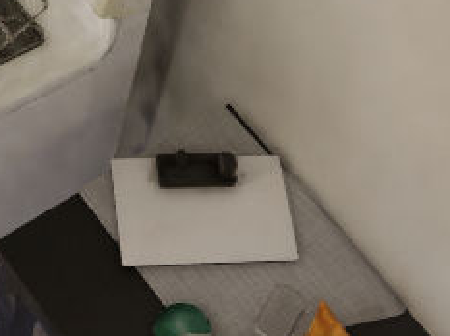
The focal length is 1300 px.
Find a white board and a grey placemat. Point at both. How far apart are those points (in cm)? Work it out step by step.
White board: at (242, 223), depth: about 218.2 cm
Grey placemat: at (354, 286), depth: about 214.8 cm
Gap in the image plane: about 20.9 cm
Depth gap = 218.2 - 214.8 = 3.4 cm
Distance = sqrt(gap in the image plane^2 + depth gap^2) = sqrt(20.9^2 + 3.4^2) = 21.2 cm
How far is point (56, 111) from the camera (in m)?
2.19
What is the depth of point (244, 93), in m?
2.29
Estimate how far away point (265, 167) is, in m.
2.25
